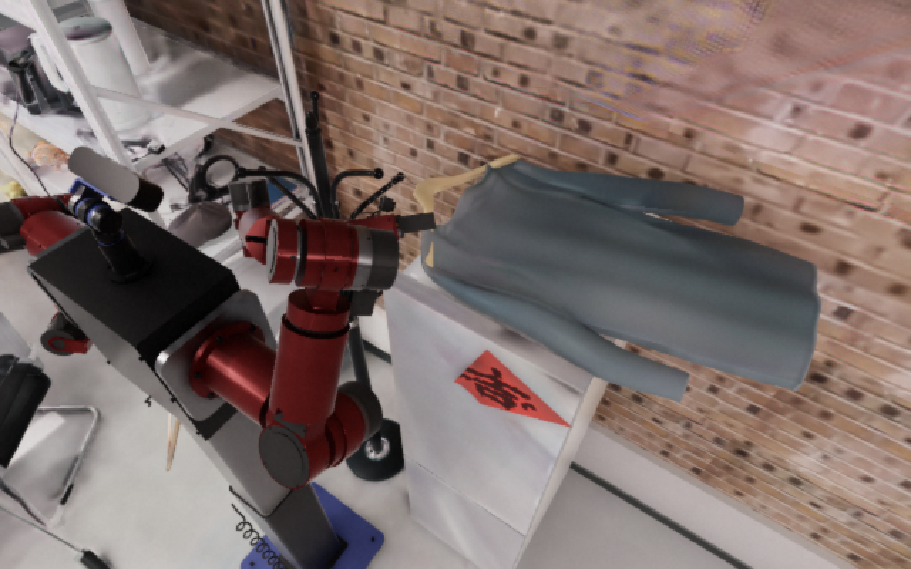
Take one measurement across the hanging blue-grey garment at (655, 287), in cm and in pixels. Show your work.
Real size ≈ 77.4 cm
Endpoints: (419, 248), (819, 315)
Size in the image = √((819 − 419)² + (315 − 248)²) = 406 px
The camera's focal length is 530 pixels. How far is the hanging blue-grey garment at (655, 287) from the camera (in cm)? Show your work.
Distance from the camera = focal length × real size ÷ size in the image = 530 × 77.4 ÷ 406 = 101.0 cm
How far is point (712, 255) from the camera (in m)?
1.130
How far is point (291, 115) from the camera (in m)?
1.780
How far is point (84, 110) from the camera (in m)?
1.239
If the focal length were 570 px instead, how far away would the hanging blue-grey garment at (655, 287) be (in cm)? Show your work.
Distance from the camera = focal length × real size ÷ size in the image = 570 × 77.4 ÷ 406 = 108.7 cm
